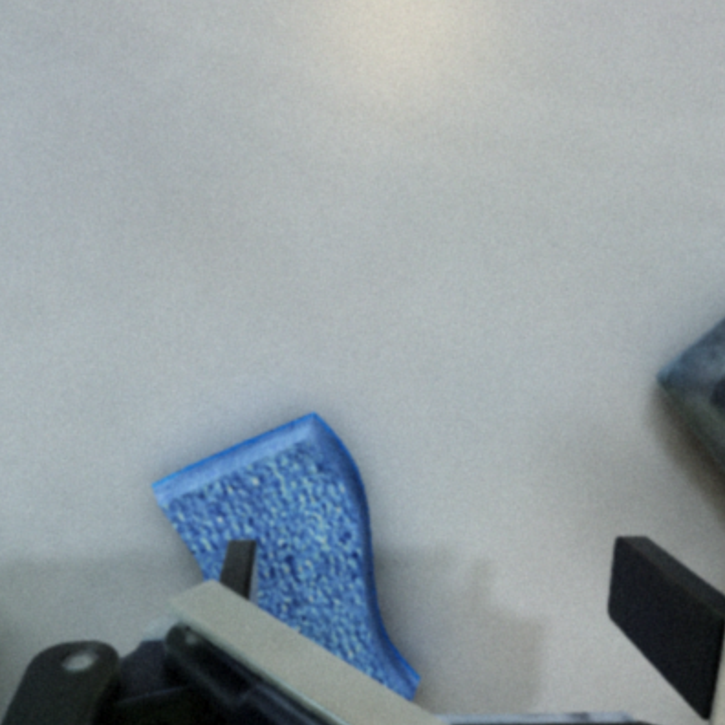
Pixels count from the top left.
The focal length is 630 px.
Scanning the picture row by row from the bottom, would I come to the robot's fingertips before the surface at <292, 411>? yes
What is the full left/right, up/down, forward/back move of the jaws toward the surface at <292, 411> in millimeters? left: 34 mm, up: 23 mm, forward: 69 mm
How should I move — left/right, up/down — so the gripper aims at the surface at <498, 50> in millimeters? right: 34 mm, up: 142 mm
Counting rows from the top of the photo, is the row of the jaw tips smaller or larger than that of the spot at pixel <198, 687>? smaller
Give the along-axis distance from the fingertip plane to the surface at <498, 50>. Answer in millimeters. around 72 mm
